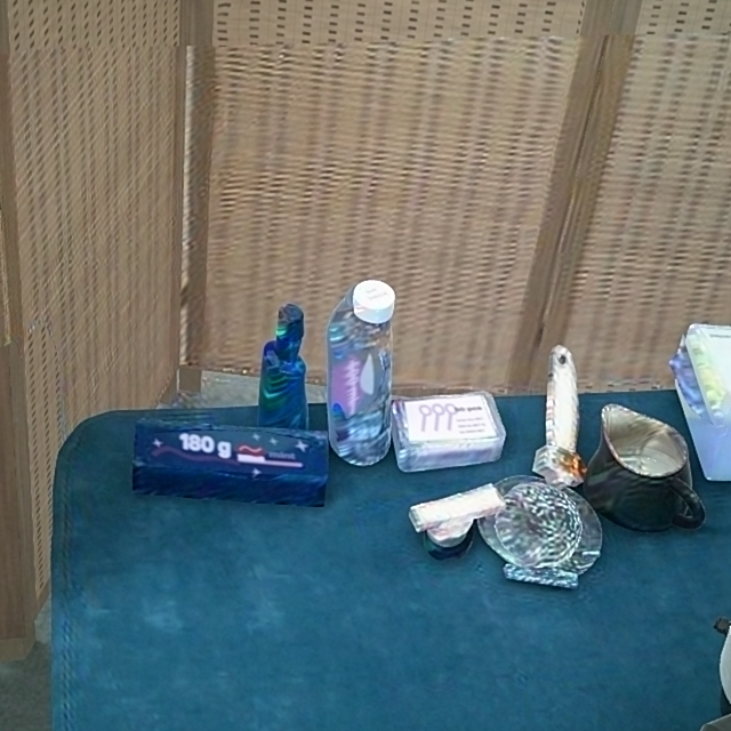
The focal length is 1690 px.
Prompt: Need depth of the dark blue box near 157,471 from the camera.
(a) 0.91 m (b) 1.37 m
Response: (b) 1.37 m

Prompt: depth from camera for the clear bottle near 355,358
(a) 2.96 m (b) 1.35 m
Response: (b) 1.35 m

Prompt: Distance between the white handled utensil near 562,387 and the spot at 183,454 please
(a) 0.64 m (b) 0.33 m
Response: (b) 0.33 m

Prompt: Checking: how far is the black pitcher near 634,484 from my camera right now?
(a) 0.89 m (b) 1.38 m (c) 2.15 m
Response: (b) 1.38 m

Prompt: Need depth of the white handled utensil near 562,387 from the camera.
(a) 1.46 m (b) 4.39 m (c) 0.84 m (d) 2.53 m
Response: (a) 1.46 m

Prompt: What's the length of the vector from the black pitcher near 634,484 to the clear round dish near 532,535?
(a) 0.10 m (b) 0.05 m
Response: (a) 0.10 m

